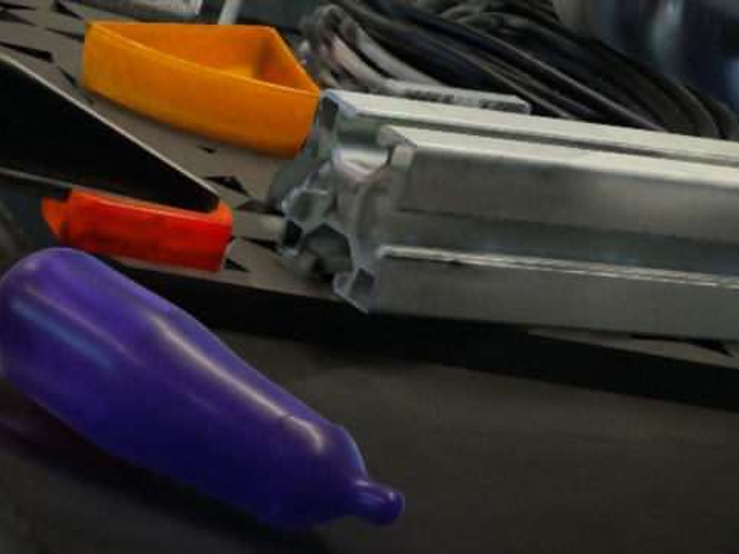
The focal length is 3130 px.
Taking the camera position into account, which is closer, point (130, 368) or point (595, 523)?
point (130, 368)

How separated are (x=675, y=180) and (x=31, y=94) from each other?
0.492 ft

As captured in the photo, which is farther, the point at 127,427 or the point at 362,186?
the point at 362,186

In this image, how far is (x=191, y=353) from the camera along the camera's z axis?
55.7 cm

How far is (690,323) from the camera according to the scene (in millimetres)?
732

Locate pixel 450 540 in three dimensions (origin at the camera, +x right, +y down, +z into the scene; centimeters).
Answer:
(1.5, 4.9, 58.4)

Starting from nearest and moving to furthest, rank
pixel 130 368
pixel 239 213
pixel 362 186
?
pixel 130 368 → pixel 362 186 → pixel 239 213

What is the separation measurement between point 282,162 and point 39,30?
10.6cm

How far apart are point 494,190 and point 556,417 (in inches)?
2.03

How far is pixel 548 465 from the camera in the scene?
0.65 metres

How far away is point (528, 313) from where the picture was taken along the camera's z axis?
70.2 centimetres

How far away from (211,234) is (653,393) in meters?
0.12

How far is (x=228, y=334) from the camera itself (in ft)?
2.21

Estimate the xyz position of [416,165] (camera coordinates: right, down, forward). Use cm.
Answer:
(1.0, -2.4, 66.8)

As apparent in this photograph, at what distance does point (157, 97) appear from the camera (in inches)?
31.35

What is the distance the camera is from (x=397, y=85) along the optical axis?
711 mm

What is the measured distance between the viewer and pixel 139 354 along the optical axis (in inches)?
21.86
